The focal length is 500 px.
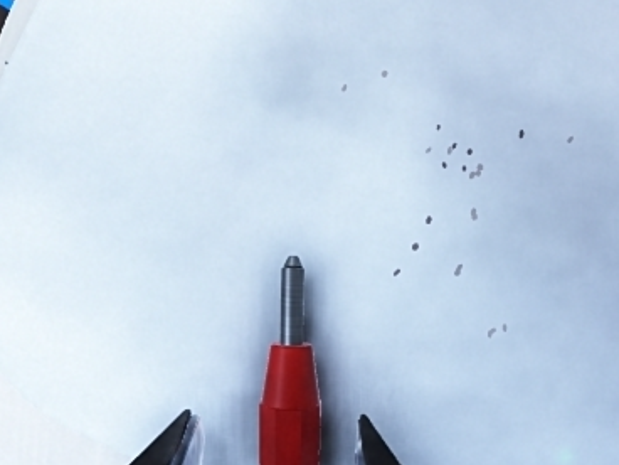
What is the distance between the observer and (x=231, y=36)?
0.108 metres

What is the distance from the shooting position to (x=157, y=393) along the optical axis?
11.3 centimetres

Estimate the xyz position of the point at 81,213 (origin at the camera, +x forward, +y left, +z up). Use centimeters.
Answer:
(11.2, 5.5, 0.4)

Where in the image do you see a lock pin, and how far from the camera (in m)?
[298,408], 0.098 m

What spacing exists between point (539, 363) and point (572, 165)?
4.8 cm

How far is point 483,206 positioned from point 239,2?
74 millimetres

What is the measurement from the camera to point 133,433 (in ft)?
0.374

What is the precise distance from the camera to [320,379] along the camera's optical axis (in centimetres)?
11.1

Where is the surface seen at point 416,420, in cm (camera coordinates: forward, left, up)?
(11.0, -2.5, -4.5)

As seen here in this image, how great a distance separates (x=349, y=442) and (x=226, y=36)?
100 mm

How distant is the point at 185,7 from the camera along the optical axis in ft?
0.354

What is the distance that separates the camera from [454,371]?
0.109 meters

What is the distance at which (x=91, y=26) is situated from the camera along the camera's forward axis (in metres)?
0.109

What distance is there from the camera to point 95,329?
0.113 m

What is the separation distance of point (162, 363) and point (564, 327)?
0.318 feet
